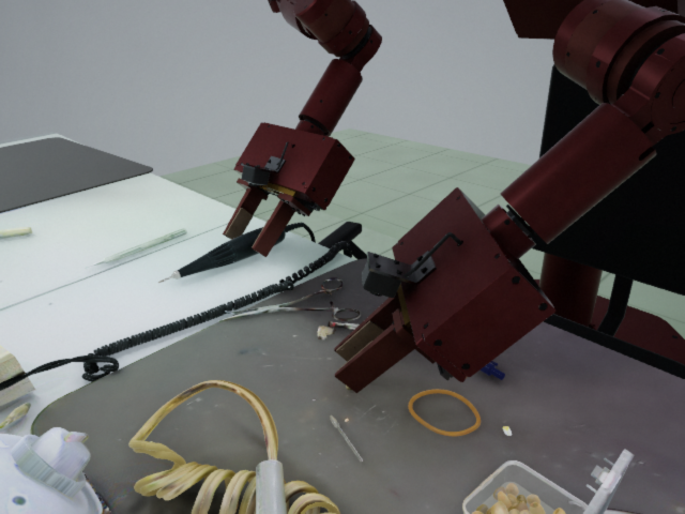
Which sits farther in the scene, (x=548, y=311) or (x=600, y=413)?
(x=600, y=413)

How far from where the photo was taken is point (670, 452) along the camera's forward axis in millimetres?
357

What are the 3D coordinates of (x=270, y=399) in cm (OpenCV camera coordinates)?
(-5.6, 11.1, 41.0)

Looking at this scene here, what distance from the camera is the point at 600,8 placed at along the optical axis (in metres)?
0.353

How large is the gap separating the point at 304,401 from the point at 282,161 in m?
0.314

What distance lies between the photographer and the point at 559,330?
1.604 feet

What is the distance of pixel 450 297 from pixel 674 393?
22.6 centimetres

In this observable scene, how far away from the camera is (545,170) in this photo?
0.334m

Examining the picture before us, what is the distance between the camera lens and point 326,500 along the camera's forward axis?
0.293 meters

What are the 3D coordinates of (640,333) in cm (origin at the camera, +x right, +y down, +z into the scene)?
(75.8, 19.5, 134.0)

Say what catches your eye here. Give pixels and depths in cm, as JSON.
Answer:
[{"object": "beige hose", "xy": [273, 435], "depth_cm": 31.1}, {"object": "locking forceps", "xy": [276, 308], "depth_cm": 52.4}, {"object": "grey handpiece", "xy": [274, 482], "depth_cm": 28.7}, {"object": "black coiled cord", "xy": [155, 333], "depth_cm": 48.8}, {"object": "beige coiled cord", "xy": [184, 473], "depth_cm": 30.9}]

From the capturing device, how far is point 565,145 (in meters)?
0.332

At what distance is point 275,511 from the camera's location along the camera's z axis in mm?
275

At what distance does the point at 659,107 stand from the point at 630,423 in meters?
0.221

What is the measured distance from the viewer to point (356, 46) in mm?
651

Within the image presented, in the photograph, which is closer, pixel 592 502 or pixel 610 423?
pixel 592 502

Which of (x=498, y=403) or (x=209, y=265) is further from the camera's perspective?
(x=209, y=265)

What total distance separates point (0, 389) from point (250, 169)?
0.328 meters
